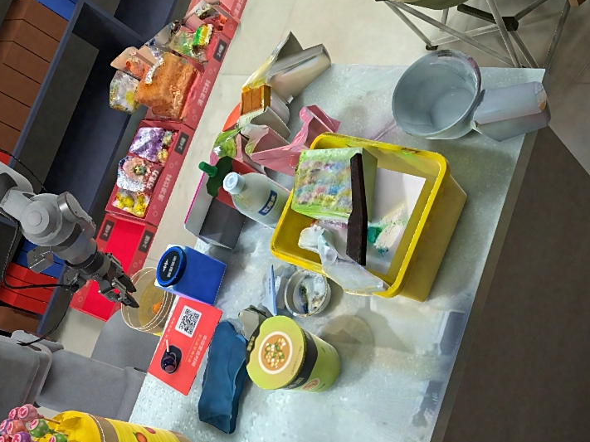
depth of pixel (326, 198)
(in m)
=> I'd say 1.10 meters.
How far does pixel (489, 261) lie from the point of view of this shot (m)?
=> Around 1.07 meters.
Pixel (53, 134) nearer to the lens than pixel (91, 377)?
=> No
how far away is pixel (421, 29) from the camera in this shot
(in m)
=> Close to 2.48 meters.
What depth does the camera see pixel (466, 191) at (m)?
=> The depth is 1.12 meters.
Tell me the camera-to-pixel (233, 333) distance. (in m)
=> Close to 1.28 meters.
